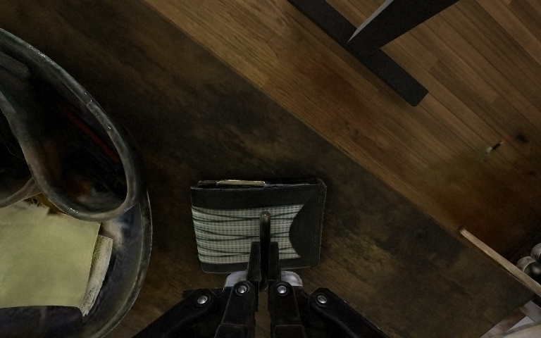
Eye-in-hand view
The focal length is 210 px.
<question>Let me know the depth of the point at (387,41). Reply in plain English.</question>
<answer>The point at (387,41) has a depth from the camera of 61.8 cm.</answer>
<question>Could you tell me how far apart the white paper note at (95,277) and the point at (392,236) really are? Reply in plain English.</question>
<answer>Taking depth into account, the white paper note at (95,277) and the point at (392,236) are 28.9 cm apart.</answer>
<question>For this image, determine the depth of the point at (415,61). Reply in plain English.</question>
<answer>The point at (415,61) is at a depth of 85.8 cm.</answer>
